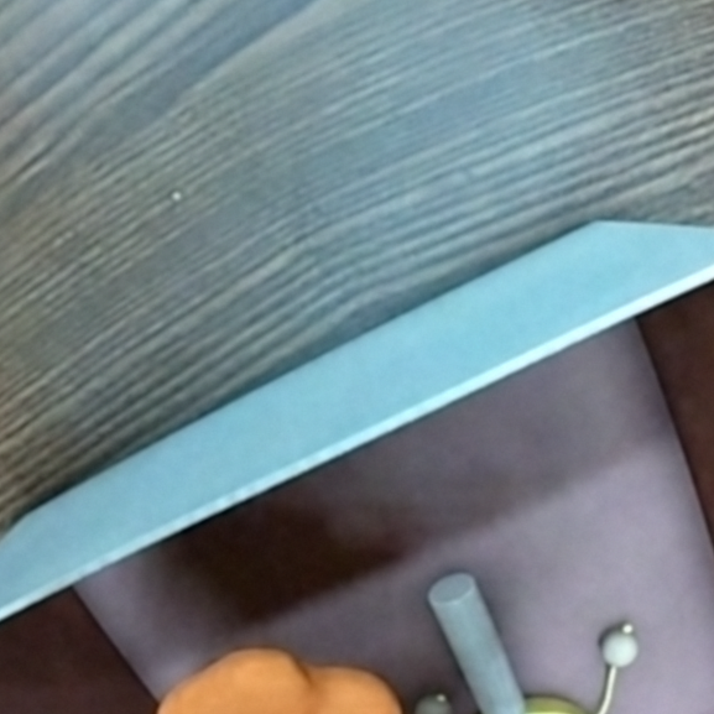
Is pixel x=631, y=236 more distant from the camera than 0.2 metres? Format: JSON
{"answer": false}

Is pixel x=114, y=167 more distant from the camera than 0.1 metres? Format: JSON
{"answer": true}

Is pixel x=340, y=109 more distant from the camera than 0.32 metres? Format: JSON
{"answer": false}

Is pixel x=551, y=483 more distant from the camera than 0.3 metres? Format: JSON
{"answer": false}

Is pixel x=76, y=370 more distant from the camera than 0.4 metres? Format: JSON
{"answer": false}

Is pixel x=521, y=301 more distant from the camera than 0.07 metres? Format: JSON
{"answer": true}

